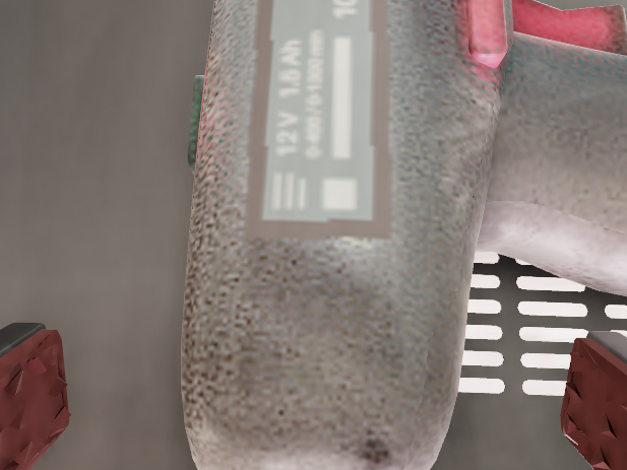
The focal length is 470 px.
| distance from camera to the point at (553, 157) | 8.8 centimeters |
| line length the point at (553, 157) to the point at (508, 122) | 1.1 centimeters |
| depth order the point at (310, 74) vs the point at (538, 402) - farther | The point at (538, 402) |
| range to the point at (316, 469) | 6.8 centimeters |
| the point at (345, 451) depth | 6.8 centimeters |
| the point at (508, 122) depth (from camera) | 8.9 centimeters |
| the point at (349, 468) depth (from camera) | 6.8 centimeters |
